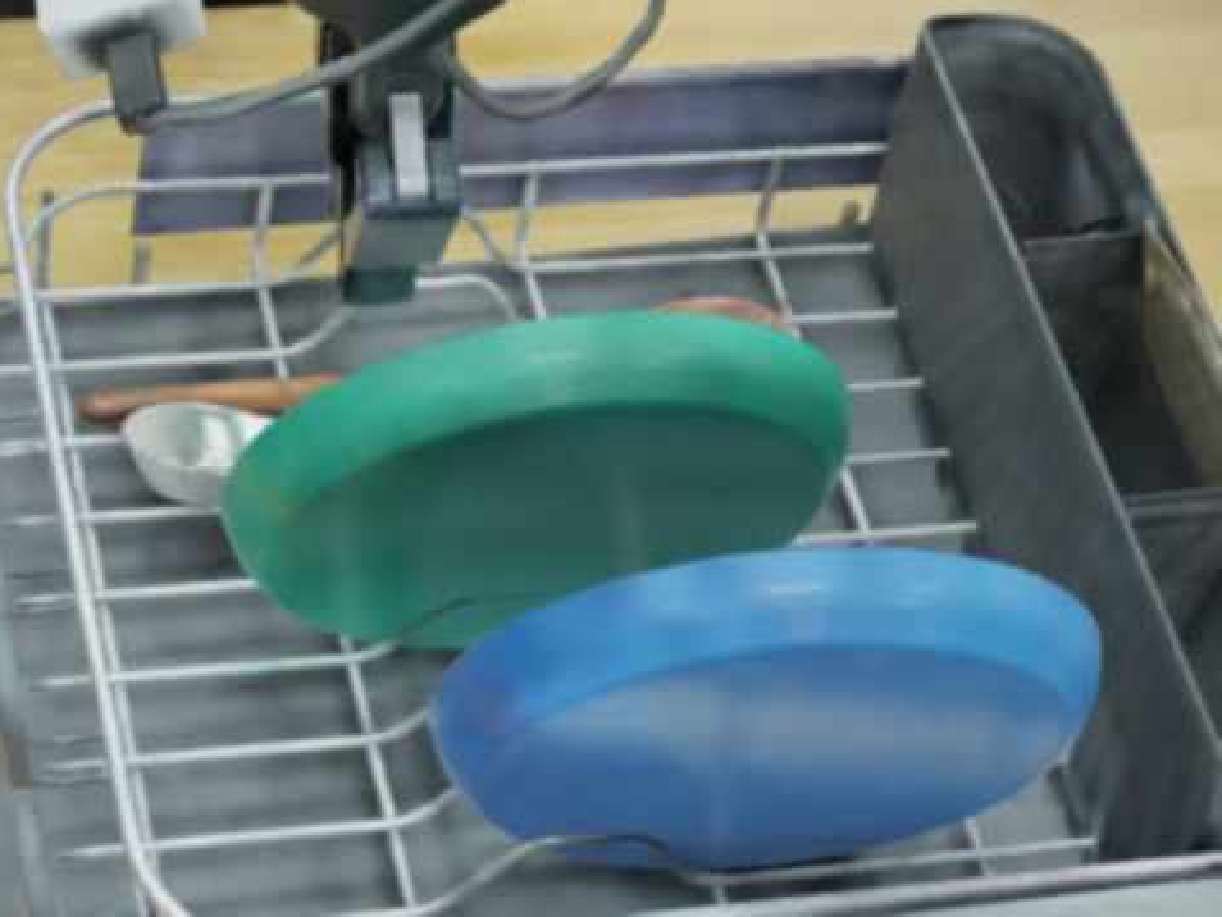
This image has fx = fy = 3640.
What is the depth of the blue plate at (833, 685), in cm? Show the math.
True span ≈ 17.8 cm
Edges: (438, 755), (1101, 660)
Apparent span = √((1101 − 438)² + (755 − 660)²) = 670 px
Depth = focal length × true span / apparent span = 3640 × 17.8 / 670 = 96.7 cm
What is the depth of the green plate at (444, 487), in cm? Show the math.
True span ≈ 17.7 cm
Edges: (241, 561), (839, 373)
Apparent span = √((839 − 241)² + (561 − 373)²) = 627 px
Depth = focal length × true span / apparent span = 3640 × 17.7 / 627 = 102.8 cm
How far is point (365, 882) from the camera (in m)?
1.077
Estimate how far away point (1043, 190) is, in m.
1.200
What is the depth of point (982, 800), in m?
1.026
